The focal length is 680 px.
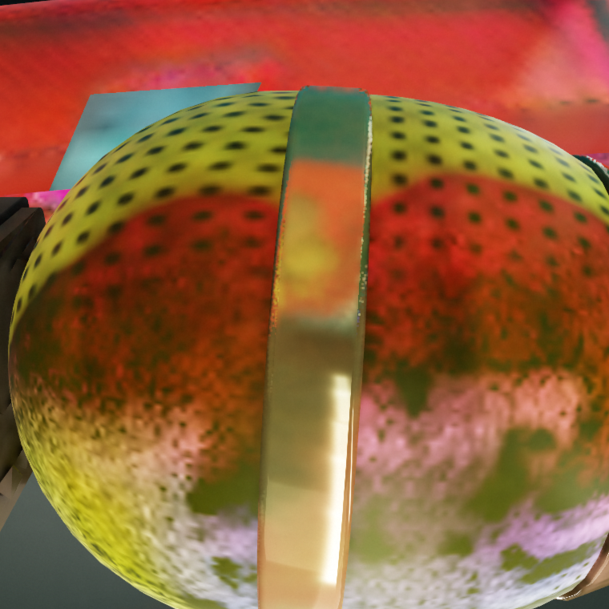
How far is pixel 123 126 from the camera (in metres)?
0.17

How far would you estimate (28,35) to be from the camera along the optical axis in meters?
0.18

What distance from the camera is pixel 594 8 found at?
175mm

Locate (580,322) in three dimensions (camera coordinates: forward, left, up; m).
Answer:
(0.048, -0.020, -0.001)

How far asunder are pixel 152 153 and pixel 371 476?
0.03 meters

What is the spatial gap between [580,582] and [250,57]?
0.15 metres

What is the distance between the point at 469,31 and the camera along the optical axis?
17.4 centimetres

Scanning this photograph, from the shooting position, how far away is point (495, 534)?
49mm

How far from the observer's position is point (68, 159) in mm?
162

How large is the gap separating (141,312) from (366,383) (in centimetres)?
1.7

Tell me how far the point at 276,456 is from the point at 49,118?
0.503 ft

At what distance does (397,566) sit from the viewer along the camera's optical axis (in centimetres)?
4.9

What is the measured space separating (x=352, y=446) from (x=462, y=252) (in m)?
0.02

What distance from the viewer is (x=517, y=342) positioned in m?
0.05

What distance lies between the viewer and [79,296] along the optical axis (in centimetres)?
5.1

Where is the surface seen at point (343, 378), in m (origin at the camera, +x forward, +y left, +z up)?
(0.045, -0.003, -0.005)

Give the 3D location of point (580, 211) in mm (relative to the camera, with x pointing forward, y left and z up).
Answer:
(53, -21, 7)
